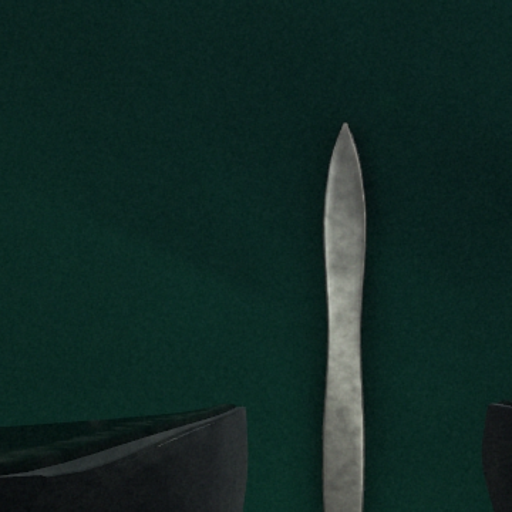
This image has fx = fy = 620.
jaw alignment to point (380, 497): right: 0.01 m and down: 0.05 m
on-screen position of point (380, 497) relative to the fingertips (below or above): below
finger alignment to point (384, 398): right: 0.01 m and down: 0.03 m
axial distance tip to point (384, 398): 0.03 m
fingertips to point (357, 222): 0.04 m
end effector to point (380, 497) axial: 0.03 m
